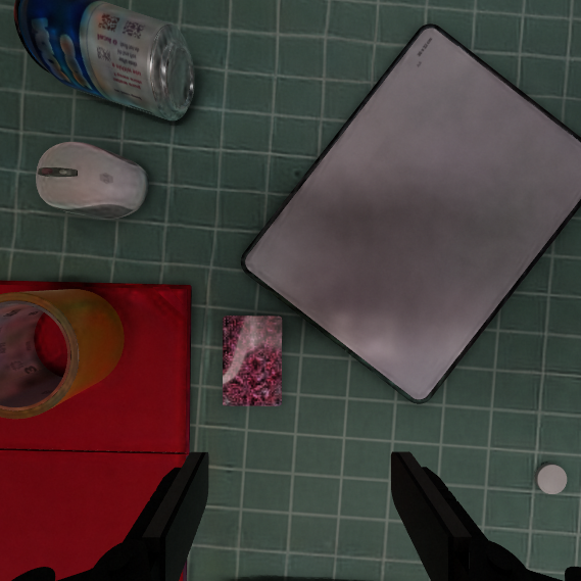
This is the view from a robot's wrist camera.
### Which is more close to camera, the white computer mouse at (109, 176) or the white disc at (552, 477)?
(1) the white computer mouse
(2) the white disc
1

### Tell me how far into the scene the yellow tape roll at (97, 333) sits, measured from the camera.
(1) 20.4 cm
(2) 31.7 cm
1

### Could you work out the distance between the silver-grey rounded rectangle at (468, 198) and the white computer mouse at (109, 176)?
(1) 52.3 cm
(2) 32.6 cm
2

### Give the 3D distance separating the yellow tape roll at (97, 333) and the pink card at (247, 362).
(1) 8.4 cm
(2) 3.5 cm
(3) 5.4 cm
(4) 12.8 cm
4

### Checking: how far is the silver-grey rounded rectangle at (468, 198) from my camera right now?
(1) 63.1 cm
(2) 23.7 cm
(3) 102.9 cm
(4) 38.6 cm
2

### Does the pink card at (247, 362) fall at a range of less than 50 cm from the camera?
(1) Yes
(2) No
1

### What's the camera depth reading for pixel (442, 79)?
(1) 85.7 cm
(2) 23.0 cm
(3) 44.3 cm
2

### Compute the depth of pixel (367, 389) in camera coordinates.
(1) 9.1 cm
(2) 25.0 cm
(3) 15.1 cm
2

